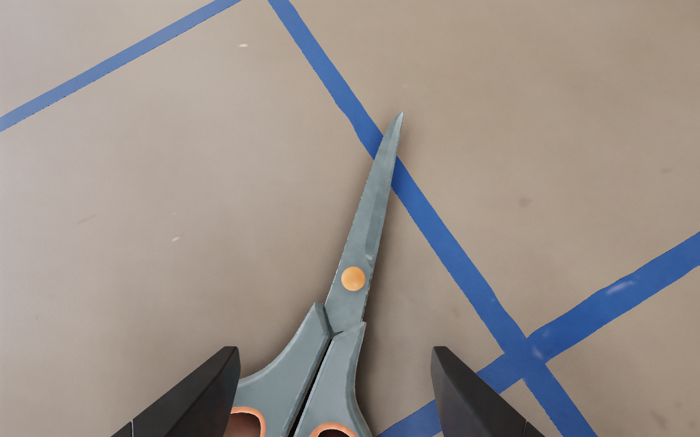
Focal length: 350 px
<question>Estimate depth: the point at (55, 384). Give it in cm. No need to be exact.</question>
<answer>~16 cm</answer>
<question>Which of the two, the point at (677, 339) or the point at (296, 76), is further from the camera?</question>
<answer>The point at (296, 76)</answer>
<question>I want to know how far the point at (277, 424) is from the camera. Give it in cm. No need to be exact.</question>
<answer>~13 cm</answer>
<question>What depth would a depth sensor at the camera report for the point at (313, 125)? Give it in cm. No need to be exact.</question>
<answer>~18 cm</answer>
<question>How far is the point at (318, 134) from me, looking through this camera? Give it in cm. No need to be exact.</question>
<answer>~18 cm</answer>
